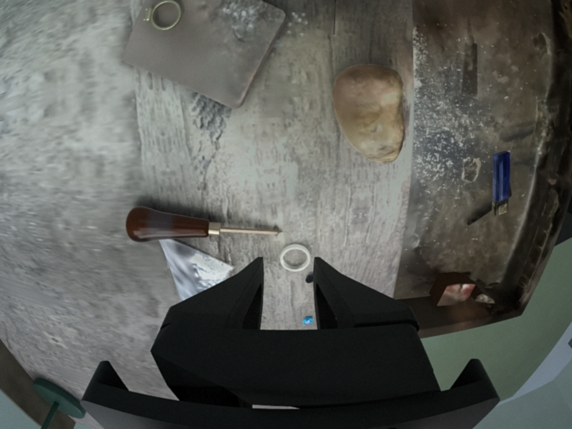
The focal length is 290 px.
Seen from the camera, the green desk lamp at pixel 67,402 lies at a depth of 0.320 metres.
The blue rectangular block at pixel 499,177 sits 0.270 metres from the camera.
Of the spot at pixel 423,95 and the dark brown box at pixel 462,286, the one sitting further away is the dark brown box at pixel 462,286.
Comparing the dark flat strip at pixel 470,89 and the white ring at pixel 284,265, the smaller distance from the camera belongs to the white ring.
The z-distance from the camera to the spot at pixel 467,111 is 0.251 metres.
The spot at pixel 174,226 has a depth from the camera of 0.172 metres.
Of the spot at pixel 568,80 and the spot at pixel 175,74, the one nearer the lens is the spot at pixel 175,74.
